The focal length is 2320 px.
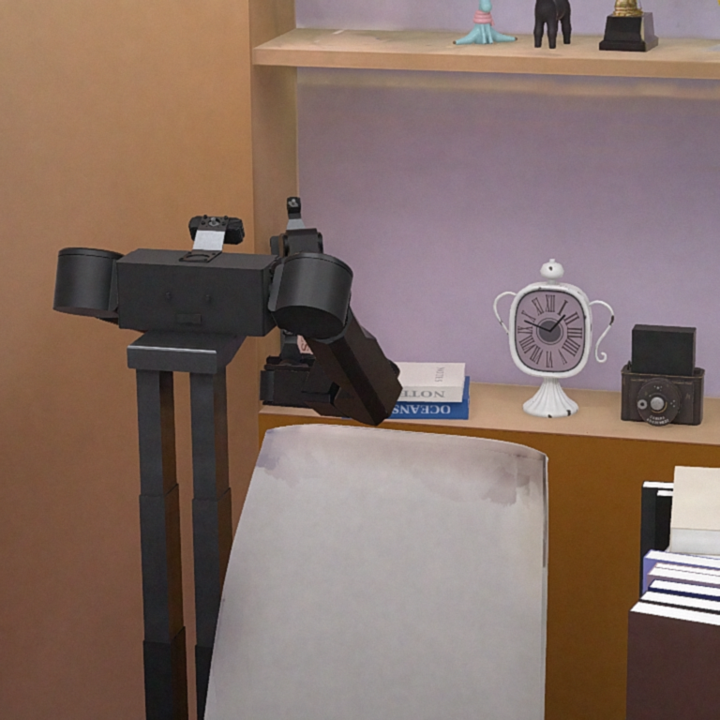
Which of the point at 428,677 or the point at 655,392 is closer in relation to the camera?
the point at 428,677

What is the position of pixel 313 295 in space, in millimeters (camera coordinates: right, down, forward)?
(-77, -106, 3840)

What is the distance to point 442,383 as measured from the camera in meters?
4.48

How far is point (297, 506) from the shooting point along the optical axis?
3.36m

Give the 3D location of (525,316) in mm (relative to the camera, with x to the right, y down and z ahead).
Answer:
(320, -84, 4491)

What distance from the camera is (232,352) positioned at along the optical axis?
3.89 metres

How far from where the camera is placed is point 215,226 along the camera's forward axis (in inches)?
157.63

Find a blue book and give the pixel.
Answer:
(452, 413)

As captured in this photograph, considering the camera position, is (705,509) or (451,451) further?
(705,509)

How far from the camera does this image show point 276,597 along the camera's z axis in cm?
336.7

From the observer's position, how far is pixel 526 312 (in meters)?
4.49

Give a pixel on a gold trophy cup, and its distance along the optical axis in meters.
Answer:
[637, 27], 4.279 meters

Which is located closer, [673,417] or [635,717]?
[635,717]

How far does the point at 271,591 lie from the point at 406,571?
0.20 meters

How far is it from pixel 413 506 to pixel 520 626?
0.769 ft

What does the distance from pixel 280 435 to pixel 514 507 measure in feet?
1.23

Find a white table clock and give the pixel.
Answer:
(553, 312)

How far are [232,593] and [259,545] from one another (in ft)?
0.27

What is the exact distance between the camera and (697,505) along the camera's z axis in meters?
3.63

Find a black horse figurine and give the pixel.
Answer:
[552,18]

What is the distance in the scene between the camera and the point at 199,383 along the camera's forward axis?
3.84 metres
